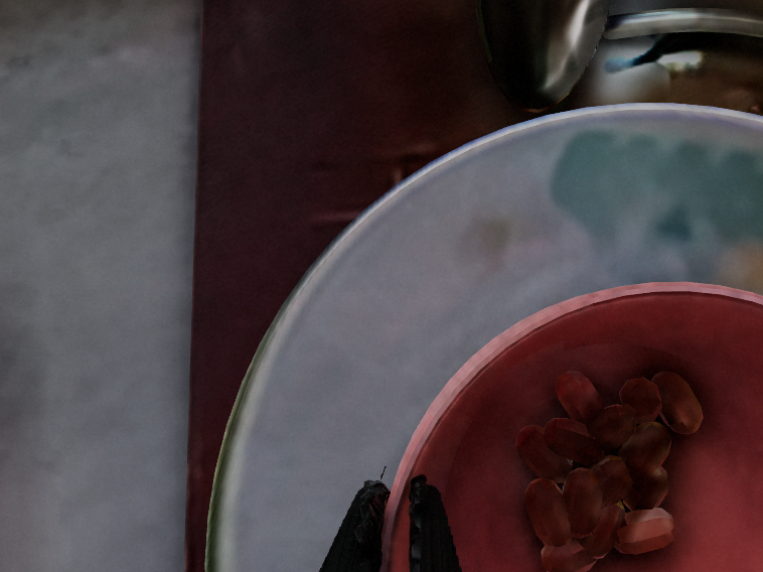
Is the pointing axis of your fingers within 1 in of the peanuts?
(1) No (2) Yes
(1)
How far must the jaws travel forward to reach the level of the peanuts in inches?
0.4 in
